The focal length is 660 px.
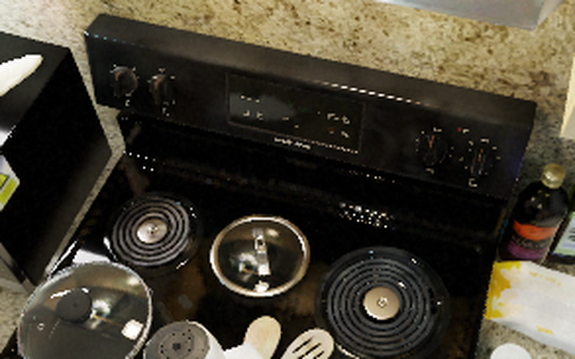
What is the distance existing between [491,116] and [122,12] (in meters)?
0.661

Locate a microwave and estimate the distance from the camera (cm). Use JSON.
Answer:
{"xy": [44, 132], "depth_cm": 119.6}

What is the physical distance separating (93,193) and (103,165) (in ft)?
0.212

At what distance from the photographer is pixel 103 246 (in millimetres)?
1249

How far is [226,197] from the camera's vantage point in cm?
129.7

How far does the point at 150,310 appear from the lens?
3.415 feet

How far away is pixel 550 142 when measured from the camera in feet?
3.561

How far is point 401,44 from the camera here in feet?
3.403

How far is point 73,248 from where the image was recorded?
1.245 metres

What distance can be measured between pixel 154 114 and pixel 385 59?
0.427 meters

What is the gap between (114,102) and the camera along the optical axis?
1.231 metres

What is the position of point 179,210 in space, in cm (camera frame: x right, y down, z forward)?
(-20.2, 6.1, 127.1)

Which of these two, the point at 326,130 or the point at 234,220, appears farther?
the point at 234,220

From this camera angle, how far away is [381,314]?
3.645 ft

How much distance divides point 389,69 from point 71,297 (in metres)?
0.610

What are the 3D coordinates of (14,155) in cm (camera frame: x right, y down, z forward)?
(-44.6, -3.7, 112.9)

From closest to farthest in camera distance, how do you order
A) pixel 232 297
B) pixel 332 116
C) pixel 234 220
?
pixel 332 116 < pixel 232 297 < pixel 234 220
